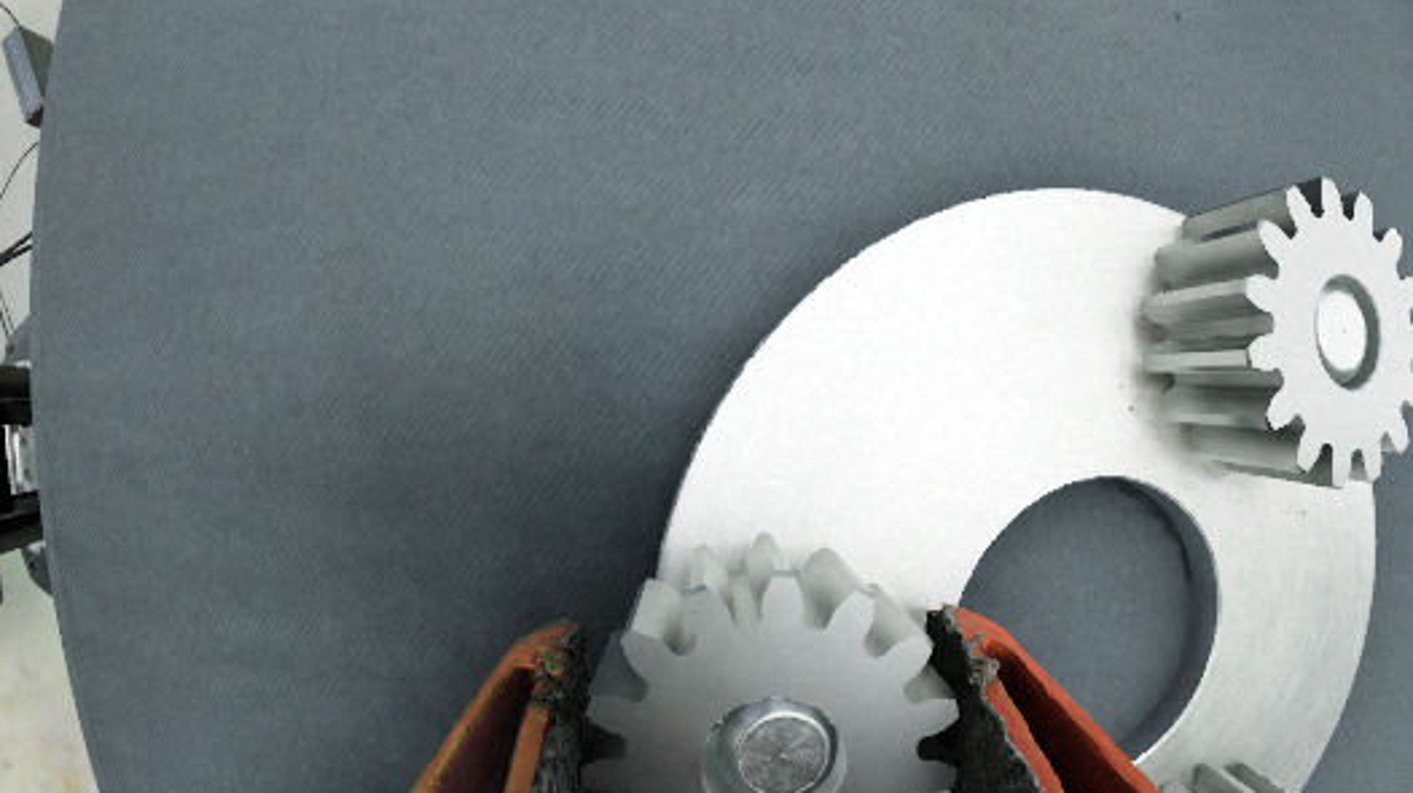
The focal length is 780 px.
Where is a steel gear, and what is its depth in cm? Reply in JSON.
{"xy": [667, 740], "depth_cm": 8.0}
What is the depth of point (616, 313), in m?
0.11
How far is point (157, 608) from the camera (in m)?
0.11
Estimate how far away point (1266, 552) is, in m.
0.11
